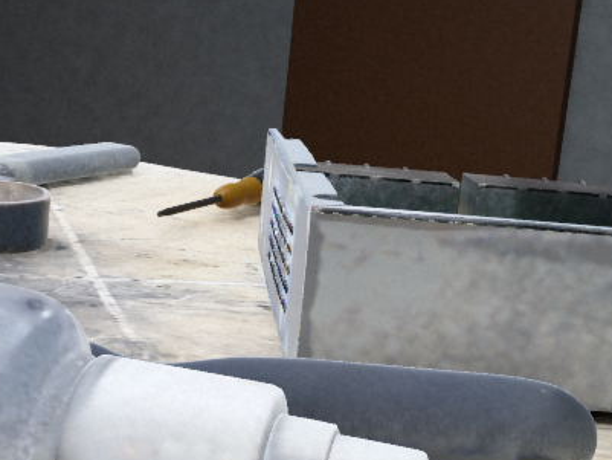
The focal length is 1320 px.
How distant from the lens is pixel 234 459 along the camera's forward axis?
0.19 metres

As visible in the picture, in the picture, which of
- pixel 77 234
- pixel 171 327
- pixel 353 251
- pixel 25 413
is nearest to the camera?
pixel 25 413

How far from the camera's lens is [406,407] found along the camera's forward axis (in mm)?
250

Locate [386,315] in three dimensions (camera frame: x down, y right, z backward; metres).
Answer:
(0.020, 0.019, -0.304)

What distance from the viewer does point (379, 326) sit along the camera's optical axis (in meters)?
0.30

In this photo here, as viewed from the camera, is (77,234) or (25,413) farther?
(77,234)

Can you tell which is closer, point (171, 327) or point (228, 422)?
point (228, 422)

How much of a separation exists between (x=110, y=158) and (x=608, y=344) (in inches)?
13.38

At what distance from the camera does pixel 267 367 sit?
0.25 metres

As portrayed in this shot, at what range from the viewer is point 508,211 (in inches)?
18.10

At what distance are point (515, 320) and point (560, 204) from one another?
0.531 ft

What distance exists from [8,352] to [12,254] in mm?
246

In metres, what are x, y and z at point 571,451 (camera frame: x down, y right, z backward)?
(0.043, 0.051, -0.255)

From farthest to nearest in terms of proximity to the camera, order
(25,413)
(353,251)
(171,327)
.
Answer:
(171,327)
(353,251)
(25,413)

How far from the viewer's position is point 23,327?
0.636 ft

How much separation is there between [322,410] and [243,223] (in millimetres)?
284

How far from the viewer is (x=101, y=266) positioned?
42.7 cm

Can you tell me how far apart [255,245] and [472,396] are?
0.787 feet

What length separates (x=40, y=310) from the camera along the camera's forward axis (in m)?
0.20

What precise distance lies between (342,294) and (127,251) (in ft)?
0.55

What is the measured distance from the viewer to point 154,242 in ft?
1.55

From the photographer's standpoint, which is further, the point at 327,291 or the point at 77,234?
the point at 77,234

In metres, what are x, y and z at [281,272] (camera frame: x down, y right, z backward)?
(0.012, -0.007, -0.356)
